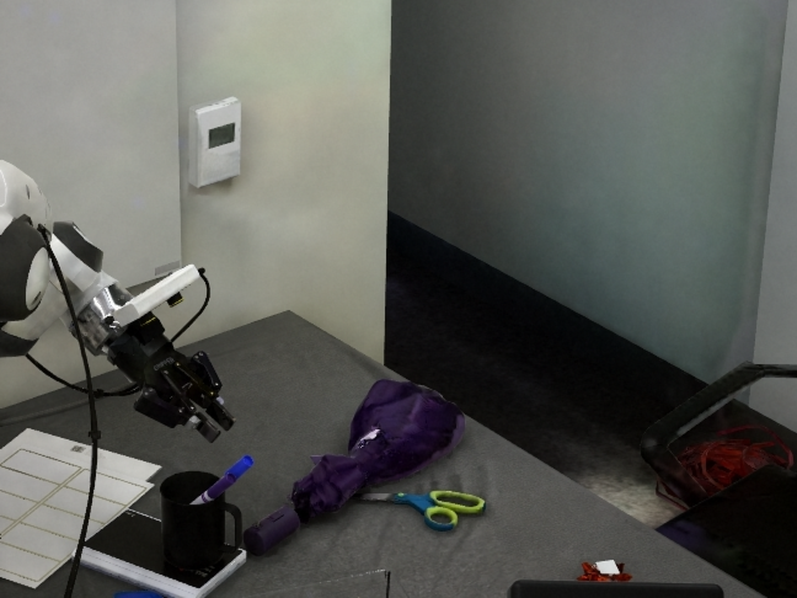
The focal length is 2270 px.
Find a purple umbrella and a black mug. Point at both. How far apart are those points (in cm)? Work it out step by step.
Purple umbrella: pixel (395, 450), depth ≈ 311.2 cm
Black mug: pixel (182, 530), depth ≈ 285.3 cm
Difference in the image plane ≈ 27.0 cm
Depth difference = 311.2 - 285.3 = 25.9 cm
Distance = sqrt(difference in the image plane^2 + depth difference^2) = sqrt(27.0^2 + 25.9^2) = 37.4 cm
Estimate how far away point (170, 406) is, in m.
2.805
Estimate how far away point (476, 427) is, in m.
3.269
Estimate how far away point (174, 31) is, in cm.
322.3
